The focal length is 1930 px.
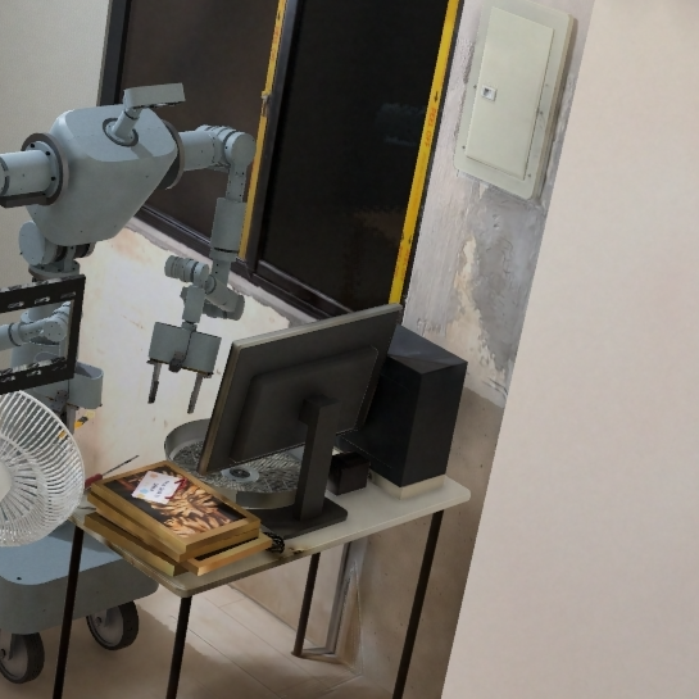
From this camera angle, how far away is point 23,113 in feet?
19.09

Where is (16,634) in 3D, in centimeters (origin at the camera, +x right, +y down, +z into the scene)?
(-82.9, 70.8, 479.1)

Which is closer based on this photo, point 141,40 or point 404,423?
point 404,423

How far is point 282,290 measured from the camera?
5.15 meters

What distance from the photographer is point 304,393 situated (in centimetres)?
433.8

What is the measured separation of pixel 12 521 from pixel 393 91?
1501 millimetres

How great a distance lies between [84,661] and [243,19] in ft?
5.70

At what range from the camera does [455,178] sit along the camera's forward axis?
15.225ft

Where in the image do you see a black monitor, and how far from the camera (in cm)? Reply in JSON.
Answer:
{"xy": [295, 380], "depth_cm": 428.5}

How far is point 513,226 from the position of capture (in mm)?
4539

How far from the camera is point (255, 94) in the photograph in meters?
5.13

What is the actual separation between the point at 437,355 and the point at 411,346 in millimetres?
71

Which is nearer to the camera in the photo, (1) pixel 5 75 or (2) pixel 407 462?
(2) pixel 407 462

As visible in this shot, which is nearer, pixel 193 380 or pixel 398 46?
pixel 398 46

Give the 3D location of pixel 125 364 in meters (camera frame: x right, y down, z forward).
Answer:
(-0.662, 0.045, 5.678)

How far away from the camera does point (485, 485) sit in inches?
186.77

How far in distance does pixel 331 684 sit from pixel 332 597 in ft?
0.79

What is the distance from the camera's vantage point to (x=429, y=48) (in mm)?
4667
